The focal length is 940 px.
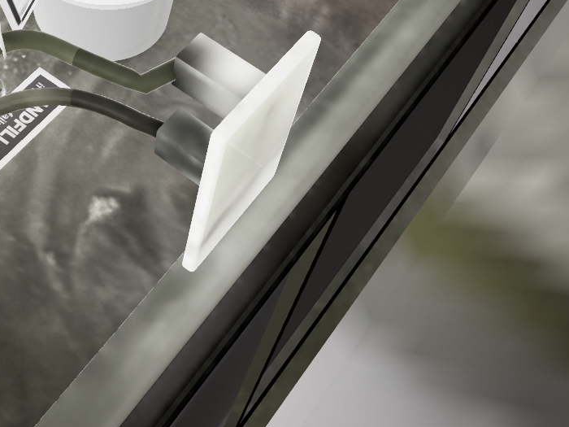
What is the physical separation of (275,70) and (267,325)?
637 mm

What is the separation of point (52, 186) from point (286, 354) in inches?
32.23

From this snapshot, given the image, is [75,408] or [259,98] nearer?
[259,98]

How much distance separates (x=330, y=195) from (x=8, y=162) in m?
0.200

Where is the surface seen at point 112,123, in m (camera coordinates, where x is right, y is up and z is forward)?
(-0.111, 0.058, 0.606)

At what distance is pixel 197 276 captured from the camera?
18.11 inches

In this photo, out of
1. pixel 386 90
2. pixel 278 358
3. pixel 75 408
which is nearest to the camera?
pixel 75 408

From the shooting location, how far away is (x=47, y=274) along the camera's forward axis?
550mm

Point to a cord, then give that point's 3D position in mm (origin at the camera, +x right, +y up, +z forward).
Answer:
(36, 40), at (-95, 66, 361)

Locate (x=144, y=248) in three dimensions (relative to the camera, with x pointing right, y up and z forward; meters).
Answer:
(-0.085, -0.021, 0.568)

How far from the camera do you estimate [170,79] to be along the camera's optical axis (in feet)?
1.196

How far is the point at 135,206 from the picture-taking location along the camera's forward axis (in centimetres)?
58.1

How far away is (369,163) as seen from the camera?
627 mm

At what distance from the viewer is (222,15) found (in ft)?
2.178

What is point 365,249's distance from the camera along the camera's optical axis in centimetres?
145.7

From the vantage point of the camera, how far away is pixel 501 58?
1692 mm

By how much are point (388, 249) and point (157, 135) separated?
1.222 m

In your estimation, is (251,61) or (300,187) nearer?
(300,187)
